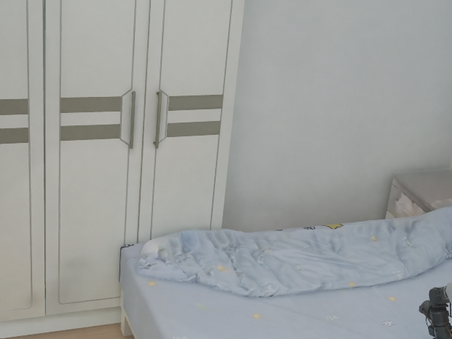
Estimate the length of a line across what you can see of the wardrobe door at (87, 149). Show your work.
Physical span ≈ 39.1 cm
Opposite edges: (45, 149), (141, 149)
Span in the image = 141 − 45 = 96 px
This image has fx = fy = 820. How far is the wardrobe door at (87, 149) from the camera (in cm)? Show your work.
Depth = focal length × physical span ÷ span in the image = 820 × 39.1 ÷ 96 = 334.0 cm
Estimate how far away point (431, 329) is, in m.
2.961
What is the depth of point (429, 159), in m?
4.759
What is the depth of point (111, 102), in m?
3.295
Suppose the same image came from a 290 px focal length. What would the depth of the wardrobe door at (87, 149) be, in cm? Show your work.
Depth = focal length × physical span ÷ span in the image = 290 × 39.1 ÷ 96 = 118.1 cm
